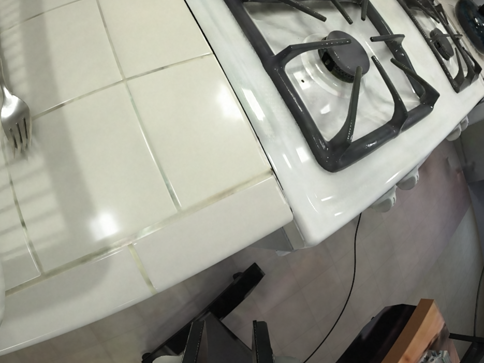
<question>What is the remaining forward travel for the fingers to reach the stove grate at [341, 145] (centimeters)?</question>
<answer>Approximately 10.0 cm.</answer>
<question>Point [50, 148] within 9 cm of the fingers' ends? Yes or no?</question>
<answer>no</answer>
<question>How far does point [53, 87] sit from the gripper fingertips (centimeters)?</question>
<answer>Point [53, 87] is 21.1 cm away.</answer>
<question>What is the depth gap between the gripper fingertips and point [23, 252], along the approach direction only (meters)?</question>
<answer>0.019 m along the approach axis.</answer>
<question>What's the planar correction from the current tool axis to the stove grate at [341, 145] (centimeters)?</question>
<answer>Move 9.3 cm to the right and 10.2 cm up.</answer>
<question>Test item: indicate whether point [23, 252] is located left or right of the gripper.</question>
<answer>For point [23, 252], it's left.</answer>
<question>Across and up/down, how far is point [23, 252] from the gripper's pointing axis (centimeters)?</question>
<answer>The alignment correction needed for point [23, 252] in the gripper's own frame is 14.6 cm to the left and 2.7 cm up.</answer>
